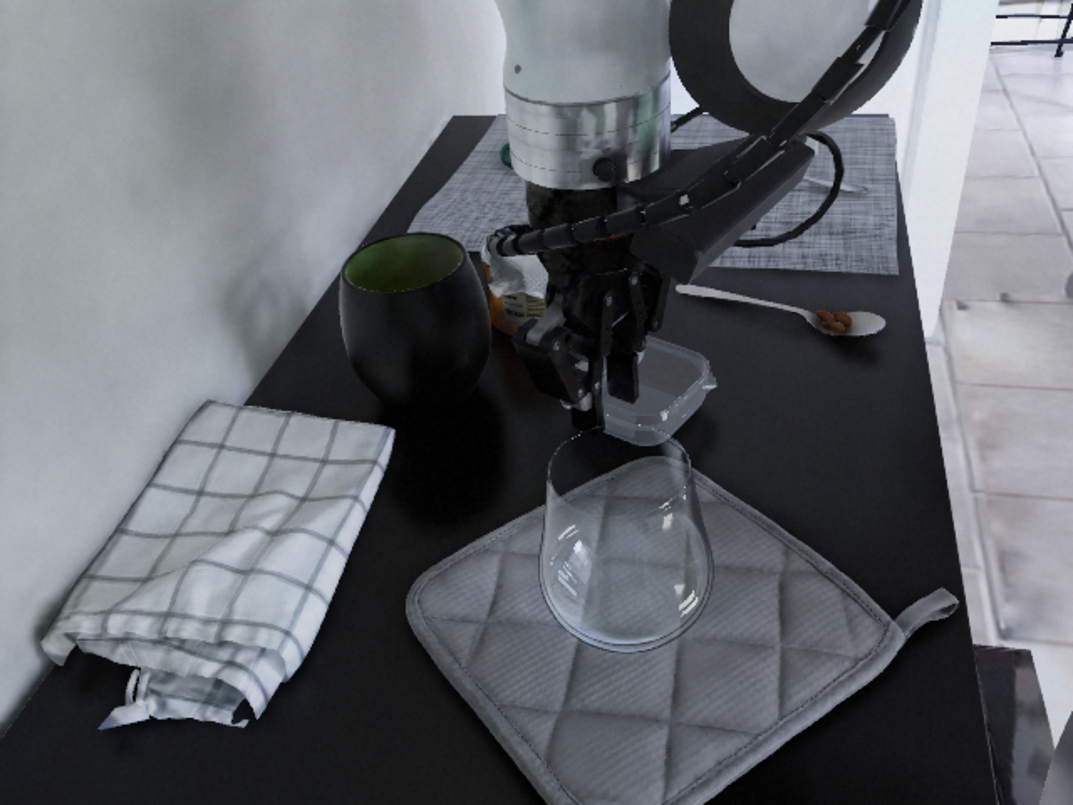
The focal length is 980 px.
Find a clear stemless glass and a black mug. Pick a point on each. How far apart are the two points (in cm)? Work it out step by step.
Clear stemless glass: pixel (639, 508), depth ~ 54.6 cm
Black mug: pixel (393, 307), depth ~ 64.5 cm
Gap in the image plane ~ 19.4 cm
Depth gap = 64.5 - 54.6 = 9.9 cm
Total distance = sqrt(gap in the image plane**2 + depth gap**2) = sqrt(19.4**2 + 9.9**2) = 21.8 cm
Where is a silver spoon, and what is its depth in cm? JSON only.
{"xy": [872, 326], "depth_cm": 73.6}
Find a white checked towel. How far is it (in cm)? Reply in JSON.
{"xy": [193, 554], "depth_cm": 58.6}
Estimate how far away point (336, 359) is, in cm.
78.4
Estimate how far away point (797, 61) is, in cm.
38.2
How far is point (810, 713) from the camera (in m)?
0.480
